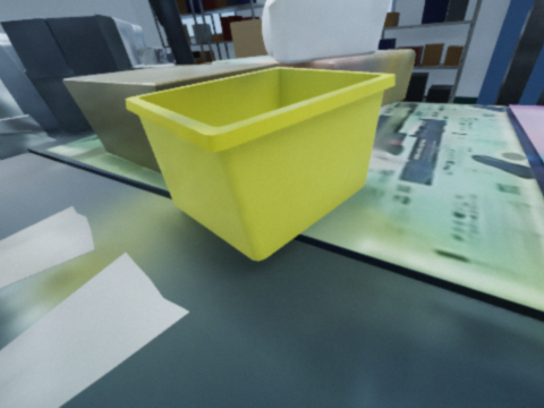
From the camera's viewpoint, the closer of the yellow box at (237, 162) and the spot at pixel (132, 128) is the yellow box at (237, 162).
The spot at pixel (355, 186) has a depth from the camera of 18.2 centimetres.
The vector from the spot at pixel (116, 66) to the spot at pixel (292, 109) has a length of 41.7 centimetres.
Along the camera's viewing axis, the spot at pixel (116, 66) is 39.6 centimetres out.
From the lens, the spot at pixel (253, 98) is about 22.0 centimetres away.
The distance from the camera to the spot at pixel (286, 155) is 11.6 centimetres.
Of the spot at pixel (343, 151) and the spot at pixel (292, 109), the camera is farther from the spot at pixel (343, 151).
